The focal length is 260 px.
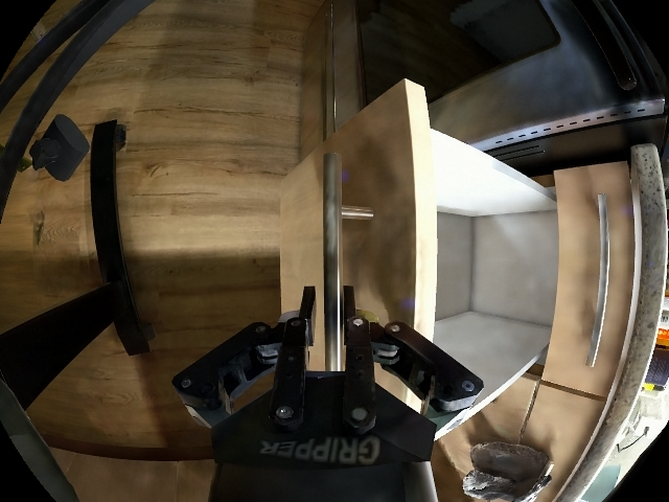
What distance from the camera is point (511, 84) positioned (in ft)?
0.632

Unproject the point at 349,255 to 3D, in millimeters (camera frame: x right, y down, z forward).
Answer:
(12, 4, 199)

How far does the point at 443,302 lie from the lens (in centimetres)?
52.6

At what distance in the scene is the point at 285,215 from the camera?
1.206ft

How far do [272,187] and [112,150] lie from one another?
1.676 feet

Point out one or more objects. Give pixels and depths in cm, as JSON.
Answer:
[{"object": "cloth towel", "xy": [513, 462], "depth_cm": 24.5}, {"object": "drawer", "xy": [610, 274], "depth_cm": 18.6}]

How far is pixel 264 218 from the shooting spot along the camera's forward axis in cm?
77.7

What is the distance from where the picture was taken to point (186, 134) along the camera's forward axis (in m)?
0.651

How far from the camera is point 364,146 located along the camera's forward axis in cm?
17.7

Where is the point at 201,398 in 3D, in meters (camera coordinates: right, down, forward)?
(-0.052, 0.058, 0.080)

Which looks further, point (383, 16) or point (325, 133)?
point (325, 133)

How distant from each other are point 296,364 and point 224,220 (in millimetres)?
712

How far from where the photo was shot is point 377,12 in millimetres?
377

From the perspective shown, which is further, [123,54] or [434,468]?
[123,54]

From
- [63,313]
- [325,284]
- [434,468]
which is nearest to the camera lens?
[325,284]

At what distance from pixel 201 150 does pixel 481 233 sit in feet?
2.674

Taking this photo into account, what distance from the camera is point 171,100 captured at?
61.5cm

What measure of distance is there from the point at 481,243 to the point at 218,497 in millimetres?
642
